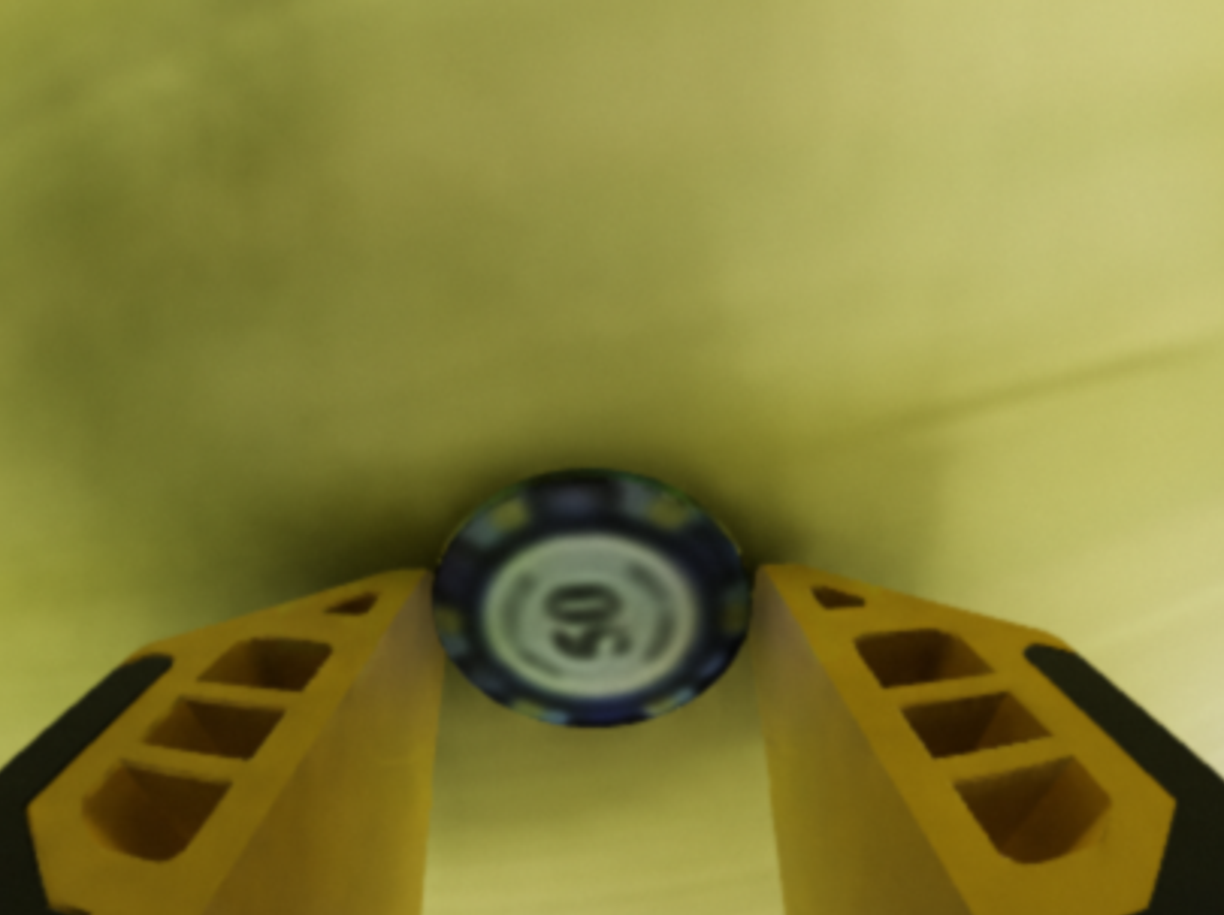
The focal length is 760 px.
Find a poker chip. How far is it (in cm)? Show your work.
Location: (648, 596)
Opposite edges: (432, 597), (752, 597)
Size in pixels = 752 - 432 = 320 px
Actual size ≈ 3.9 cm
Distance = focal length · actual size / size in pixels = 760 · 3.9 / 320 = 9.3 cm
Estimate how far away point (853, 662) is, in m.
0.064
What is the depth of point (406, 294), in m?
0.078
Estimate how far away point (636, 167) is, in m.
0.073
